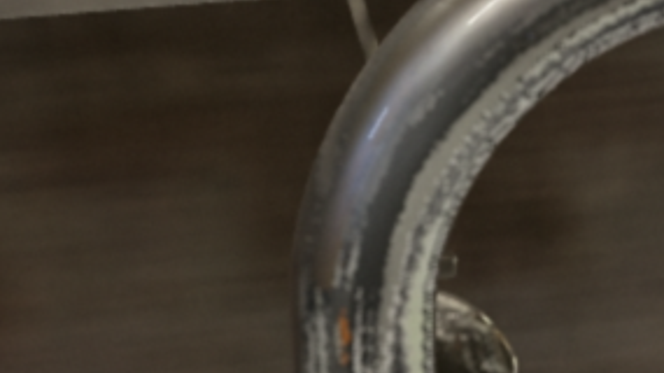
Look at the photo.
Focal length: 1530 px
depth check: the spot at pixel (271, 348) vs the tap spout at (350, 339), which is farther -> the spot at pixel (271, 348)
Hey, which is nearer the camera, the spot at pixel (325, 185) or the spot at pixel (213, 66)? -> the spot at pixel (325, 185)
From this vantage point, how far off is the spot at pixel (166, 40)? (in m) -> 0.292m
